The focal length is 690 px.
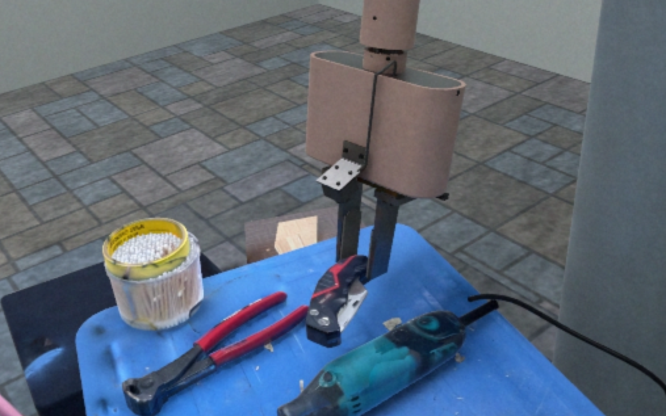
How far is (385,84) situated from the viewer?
56.1 centimetres

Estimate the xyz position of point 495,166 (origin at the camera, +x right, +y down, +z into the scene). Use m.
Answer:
(0.465, -0.121, 1.981)

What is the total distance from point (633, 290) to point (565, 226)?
0.968 m

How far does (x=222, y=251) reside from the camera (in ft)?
5.575

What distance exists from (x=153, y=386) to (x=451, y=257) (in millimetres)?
1088

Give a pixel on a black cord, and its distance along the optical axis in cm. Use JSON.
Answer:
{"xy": [481, 297], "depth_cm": 69.1}

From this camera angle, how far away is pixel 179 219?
1830mm

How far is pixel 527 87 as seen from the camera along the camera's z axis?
2440 mm

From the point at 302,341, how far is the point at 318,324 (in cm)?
12.3

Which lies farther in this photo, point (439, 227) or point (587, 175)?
point (439, 227)

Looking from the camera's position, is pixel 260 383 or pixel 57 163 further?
pixel 57 163

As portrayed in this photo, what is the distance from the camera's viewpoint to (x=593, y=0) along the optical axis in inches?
90.71

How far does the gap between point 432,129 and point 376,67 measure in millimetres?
74

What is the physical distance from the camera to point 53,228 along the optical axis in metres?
1.826

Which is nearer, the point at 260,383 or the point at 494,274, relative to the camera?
the point at 260,383

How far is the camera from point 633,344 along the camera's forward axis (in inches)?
31.96

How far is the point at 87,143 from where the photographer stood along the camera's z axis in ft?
7.385

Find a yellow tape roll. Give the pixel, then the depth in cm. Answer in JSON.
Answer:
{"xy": [116, 239], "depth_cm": 73.7}

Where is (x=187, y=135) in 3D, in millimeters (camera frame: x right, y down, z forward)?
(-481, -239, 2260)
